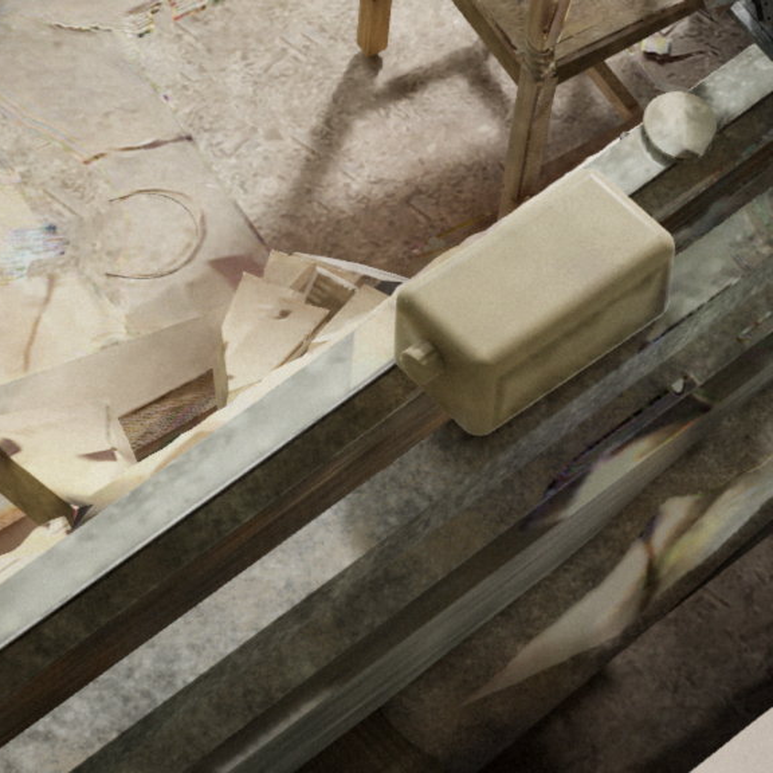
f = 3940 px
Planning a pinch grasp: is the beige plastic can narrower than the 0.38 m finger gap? Yes
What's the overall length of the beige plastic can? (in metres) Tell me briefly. That's around 0.31 m.
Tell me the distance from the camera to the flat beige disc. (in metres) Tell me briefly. Depth: 4.33 m.
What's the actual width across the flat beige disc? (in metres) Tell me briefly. About 0.08 m, judging by the image.
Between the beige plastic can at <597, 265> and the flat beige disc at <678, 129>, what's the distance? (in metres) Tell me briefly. Approximately 0.32 m.
